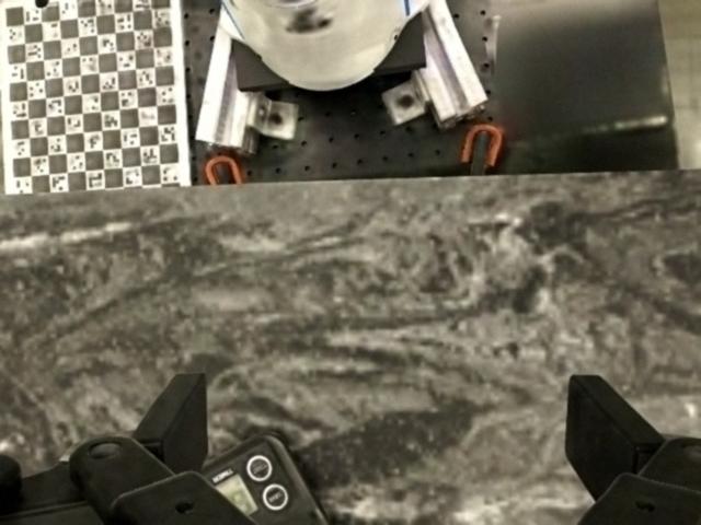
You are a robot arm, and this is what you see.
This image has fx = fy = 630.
Q1. the depth at the surface at (620,441) (millimeters)?
A1. About 120 mm.

Q2. Straight-line distance, the surface at (335,48) to the surface at (451,112) (millimeters)?
A2. Estimated: 123 mm.

Q3. Give me the range from the camera to the surface at (451,112). Use millimeters.
A3. About 563 mm.

Q4. Between the surface at (620,441) and the surface at (679,502), how far is it (millimeters)?
A4. Roughly 38 mm.

Q5. What's the depth to the surface at (596,422) (millimeters)?
A5. Close to 132 mm.

